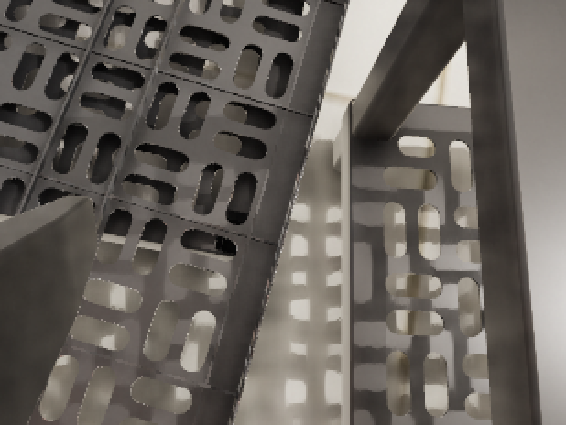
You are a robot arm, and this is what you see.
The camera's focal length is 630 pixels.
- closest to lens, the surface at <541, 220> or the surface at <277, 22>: The surface at <541, 220>.
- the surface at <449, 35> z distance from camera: 9.2 inches.
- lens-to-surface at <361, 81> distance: 15.9 inches.
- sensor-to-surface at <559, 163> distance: 5.8 inches.
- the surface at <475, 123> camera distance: 6.6 inches.
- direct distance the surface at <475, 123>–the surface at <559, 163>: 1.1 inches.
